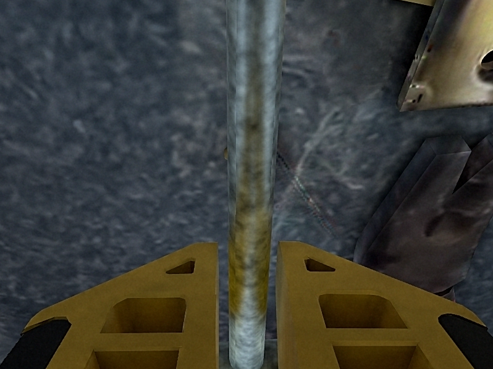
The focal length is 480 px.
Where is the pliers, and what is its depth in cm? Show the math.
Position in the image: (418, 226)
Edges: (395, 183), (486, 228)
Size in the image = √((486 - 395)² + (228 - 183)²) = 102 px
True size ≈ 3.4 cm
Depth = focal length · true size / size in the image = 480 · 3.4 / 102 = 16.0 cm
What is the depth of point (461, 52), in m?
0.118
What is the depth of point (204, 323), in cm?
6.5
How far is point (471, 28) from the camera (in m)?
0.114
